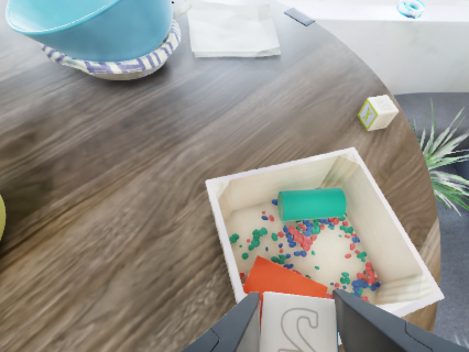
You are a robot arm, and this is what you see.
Euclidean distance the wooden box @ (389, 259) to the green block @ (295, 204): 90 millimeters
width across the green block @ (295, 204): 27 millimeters
lens-to-block @ (303, 337) distance: 92 millimeters
length estimate for the green block @ (295, 204): 63 millimeters
larger camera distance the wooden box @ (389, 259) or the white napkin @ (222, 39): the white napkin
